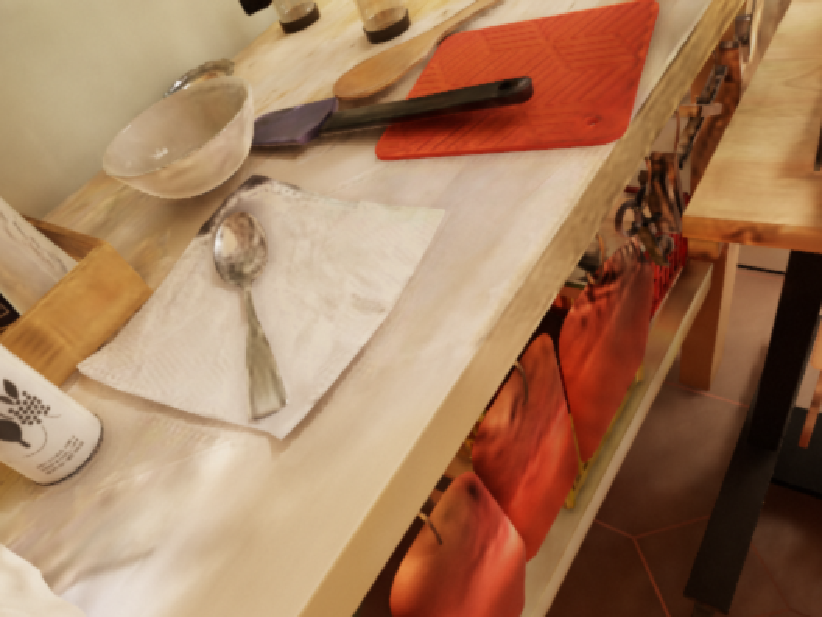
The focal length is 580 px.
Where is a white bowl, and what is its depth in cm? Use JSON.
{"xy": [217, 126], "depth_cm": 55.4}
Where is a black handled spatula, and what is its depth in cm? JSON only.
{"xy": [290, 119], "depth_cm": 53.7}
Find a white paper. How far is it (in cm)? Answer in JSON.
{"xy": [315, 318], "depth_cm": 36.0}
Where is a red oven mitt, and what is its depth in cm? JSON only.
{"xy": [609, 312], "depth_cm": 55.9}
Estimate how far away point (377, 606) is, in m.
0.73
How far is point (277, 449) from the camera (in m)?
0.31
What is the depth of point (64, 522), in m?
0.33
